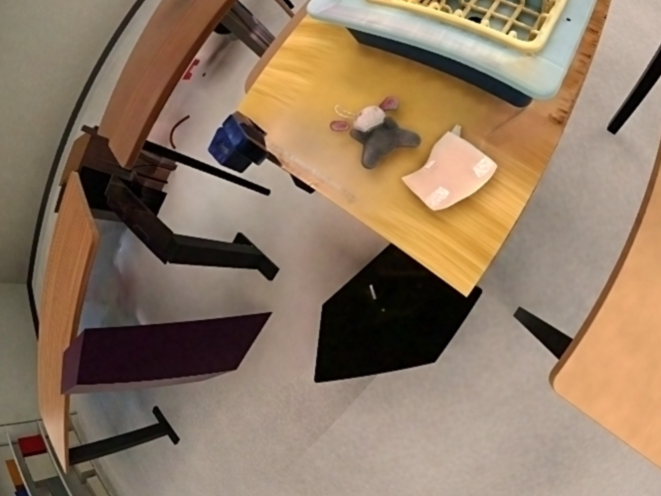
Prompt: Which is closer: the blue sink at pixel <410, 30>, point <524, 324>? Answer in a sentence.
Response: It looks like the blue sink at pixel <410, 30> is nearer.

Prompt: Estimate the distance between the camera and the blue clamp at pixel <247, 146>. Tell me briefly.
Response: Close to 30 cm.

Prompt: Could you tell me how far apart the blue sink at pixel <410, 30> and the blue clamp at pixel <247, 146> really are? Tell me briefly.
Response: About 19 cm, straight-line.

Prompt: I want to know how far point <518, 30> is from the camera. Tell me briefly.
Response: 22 cm or so.

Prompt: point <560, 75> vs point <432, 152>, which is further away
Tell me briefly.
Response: Point <432, 152> sits farther back.

